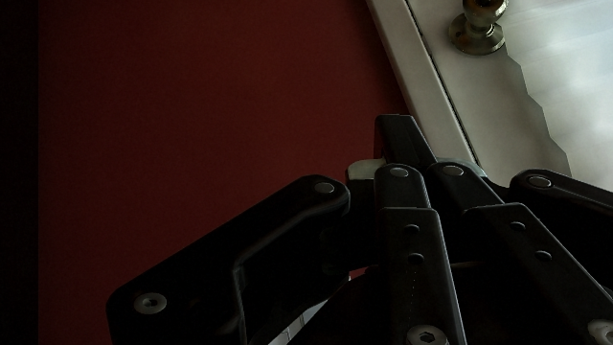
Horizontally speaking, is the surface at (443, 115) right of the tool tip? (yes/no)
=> Yes
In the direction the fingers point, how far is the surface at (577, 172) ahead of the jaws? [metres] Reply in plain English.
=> The surface at (577, 172) lies ahead of the gripper tips, along the gripper axis, by 0.314 m.
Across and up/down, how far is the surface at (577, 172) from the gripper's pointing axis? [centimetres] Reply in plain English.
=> The sideways and vertical offset from the gripper's axis to the surface at (577, 172) is 25.4 cm to the right and 17.9 cm down.
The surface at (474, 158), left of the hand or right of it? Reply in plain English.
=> To line up with the surface at (474, 158), the gripper must shift right.
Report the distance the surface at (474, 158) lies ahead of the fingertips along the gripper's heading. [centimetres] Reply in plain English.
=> The approach depth from the fingertips to the surface at (474, 158) is about 35.6 cm.
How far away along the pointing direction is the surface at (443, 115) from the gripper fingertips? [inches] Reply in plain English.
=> The forward offset of the surface at (443, 115) from the gripper's fingertips along the tool axis is 14.9 in.
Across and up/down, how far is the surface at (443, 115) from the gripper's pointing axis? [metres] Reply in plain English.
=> In the gripper's frame, pointing the fingers straight at the surface at (443, 115) calls for a shift of 0.131 m to the right and 0.142 m down.
